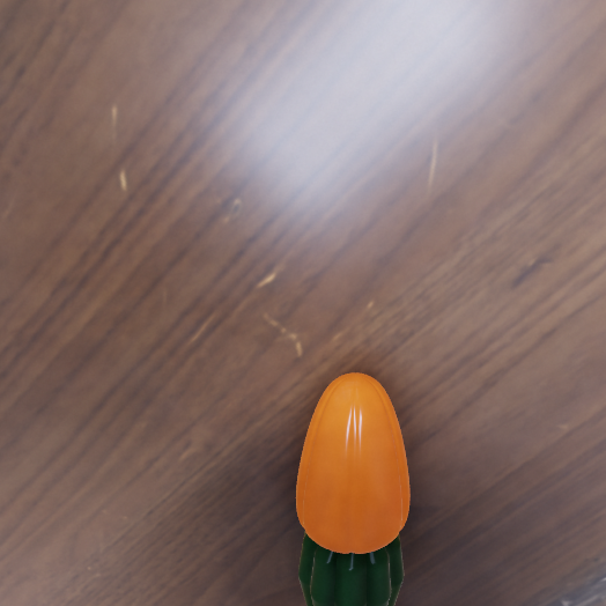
Query: Between point x=236, y=541 and the toy carrot near x=349, y=475, which is nearer the lens?
a: the toy carrot near x=349, y=475 b: point x=236, y=541
Result: a
Query: Tell me how far into the scene point x=164, y=253 sits, measured from the camera.
a: 0.272 meters b: 0.145 meters
Result: b
Query: Next, the distance between the toy carrot near x=349, y=475 and point x=459, y=12.
a: 0.066 meters b: 0.135 meters
Result: b
Query: Camera distance of point x=547, y=263?
a: 0.077 meters b: 0.127 meters
Result: b
